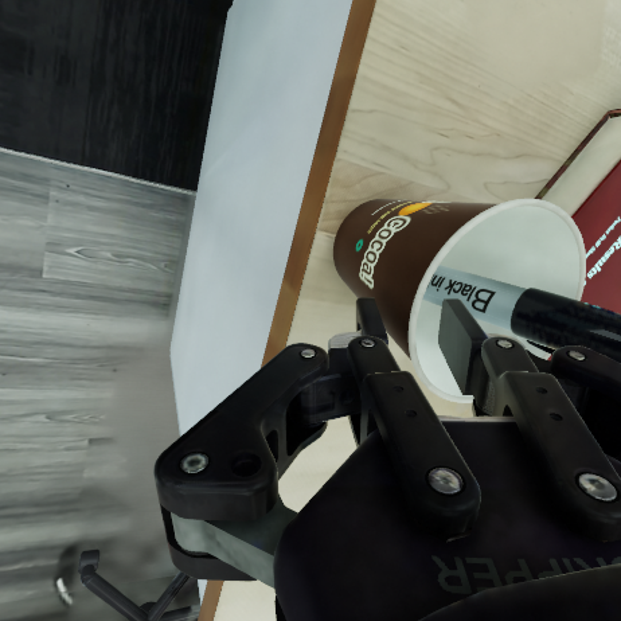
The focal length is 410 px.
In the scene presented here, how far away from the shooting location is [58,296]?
1015mm

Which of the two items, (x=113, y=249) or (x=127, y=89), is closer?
(x=127, y=89)

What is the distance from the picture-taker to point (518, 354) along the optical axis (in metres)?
0.119

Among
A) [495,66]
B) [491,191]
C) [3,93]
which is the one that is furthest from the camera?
[3,93]

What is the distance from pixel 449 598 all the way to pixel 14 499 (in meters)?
1.470

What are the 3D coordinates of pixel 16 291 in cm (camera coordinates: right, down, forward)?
(-68.6, -4.8, 97.9)

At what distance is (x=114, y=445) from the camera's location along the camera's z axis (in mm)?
1220

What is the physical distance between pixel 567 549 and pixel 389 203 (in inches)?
7.13

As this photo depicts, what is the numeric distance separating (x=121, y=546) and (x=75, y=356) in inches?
27.21

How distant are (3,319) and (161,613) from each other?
3.370 ft

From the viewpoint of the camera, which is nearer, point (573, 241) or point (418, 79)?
point (573, 241)

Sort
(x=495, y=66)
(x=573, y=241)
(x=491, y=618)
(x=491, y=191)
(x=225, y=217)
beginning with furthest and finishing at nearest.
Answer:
(x=225, y=217) → (x=491, y=191) → (x=495, y=66) → (x=573, y=241) → (x=491, y=618)

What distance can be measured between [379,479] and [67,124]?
1.065 meters

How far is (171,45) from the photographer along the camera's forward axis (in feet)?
2.946

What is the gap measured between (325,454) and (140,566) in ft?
4.764

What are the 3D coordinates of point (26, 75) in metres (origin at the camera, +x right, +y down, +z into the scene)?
(-0.578, -0.479, 0.835)

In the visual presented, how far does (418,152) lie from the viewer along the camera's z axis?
0.246 metres

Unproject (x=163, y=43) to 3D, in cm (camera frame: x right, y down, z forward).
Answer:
(-32.3, -58.7, 89.2)

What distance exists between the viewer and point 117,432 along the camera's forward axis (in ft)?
3.959

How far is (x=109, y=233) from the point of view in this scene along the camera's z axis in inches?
39.37

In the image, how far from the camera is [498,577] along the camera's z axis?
64mm

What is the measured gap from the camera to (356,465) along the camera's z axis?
8.5 centimetres

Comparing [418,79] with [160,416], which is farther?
[160,416]
